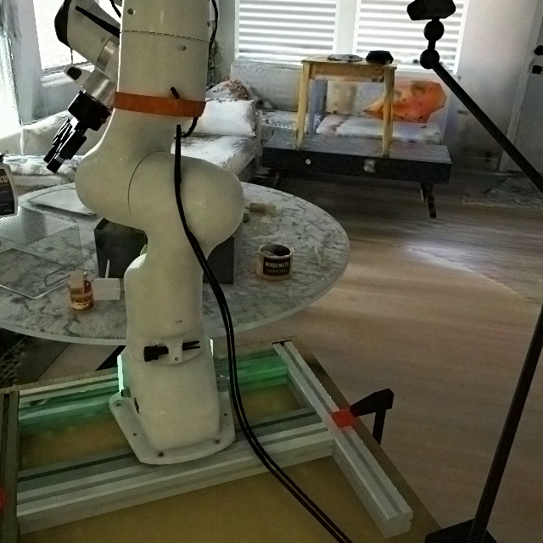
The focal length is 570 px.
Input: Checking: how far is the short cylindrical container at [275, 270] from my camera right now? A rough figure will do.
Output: about 51 in
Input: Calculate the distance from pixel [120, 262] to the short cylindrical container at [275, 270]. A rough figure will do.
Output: about 14 in
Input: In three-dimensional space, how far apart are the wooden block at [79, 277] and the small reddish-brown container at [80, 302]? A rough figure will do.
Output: about 2 in
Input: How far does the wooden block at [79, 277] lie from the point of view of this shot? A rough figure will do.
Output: about 45 in
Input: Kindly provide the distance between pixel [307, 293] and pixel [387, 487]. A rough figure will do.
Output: about 22 in
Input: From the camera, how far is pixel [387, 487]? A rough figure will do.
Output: about 30 in
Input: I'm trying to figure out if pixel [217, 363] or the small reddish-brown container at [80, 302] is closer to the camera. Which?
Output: pixel [217, 363]
